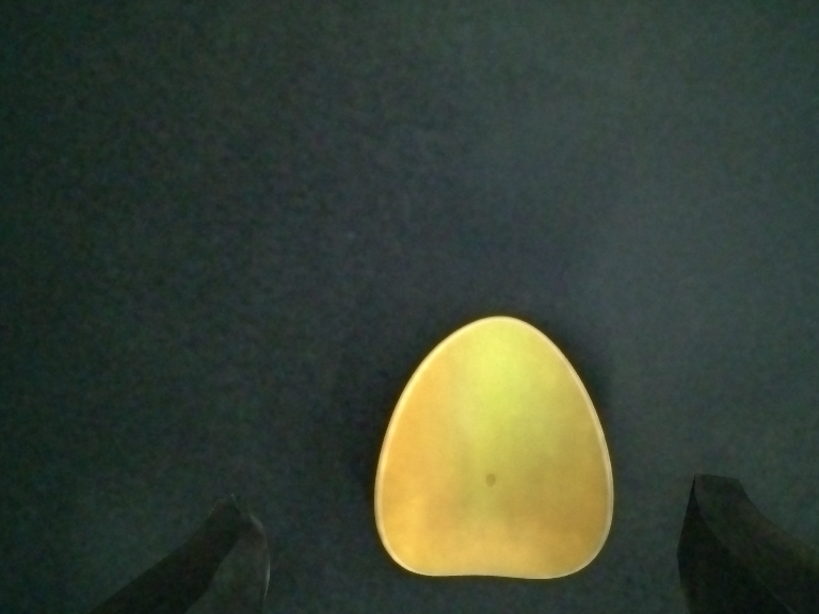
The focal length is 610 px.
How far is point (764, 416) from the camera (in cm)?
10.0
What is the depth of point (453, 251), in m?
0.09
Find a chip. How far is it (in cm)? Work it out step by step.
Position in the image: (494, 427)
Edge pixels: (382, 442), (607, 450)
Size in the image = sqrt((607 - 382)^2 + (450 - 442)^2) = 225 px
Actual size: about 3.2 cm
Depth = focal length * actual size / size in the image = 610 * 3.2 / 225 = 8.7 cm
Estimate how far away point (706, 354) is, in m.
0.10
